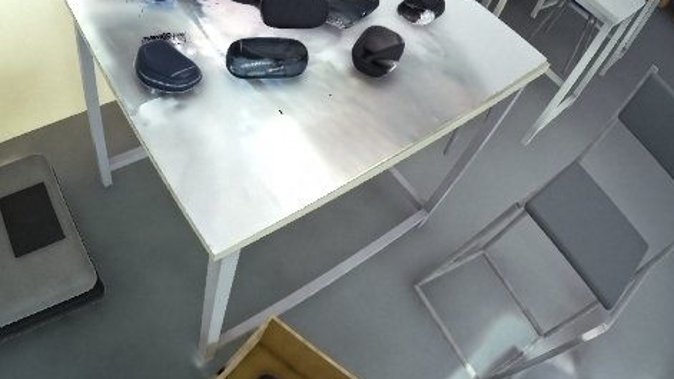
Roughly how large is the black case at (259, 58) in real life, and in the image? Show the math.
Actual span ≈ 13.8 cm
Edge pixels: (226, 58), (308, 58)
Span in the image = 308 - 226 = 82 px
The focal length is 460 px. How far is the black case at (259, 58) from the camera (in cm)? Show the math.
Distance = focal length · actual span / span in the image = 460 · 13.8 / 82 = 77.4 cm
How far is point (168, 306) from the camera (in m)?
1.218
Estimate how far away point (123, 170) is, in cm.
149.9
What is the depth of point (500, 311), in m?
1.363
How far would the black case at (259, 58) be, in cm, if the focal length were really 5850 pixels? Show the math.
Distance = focal length · actual span / span in the image = 5850 · 13.8 / 82 = 984.5 cm
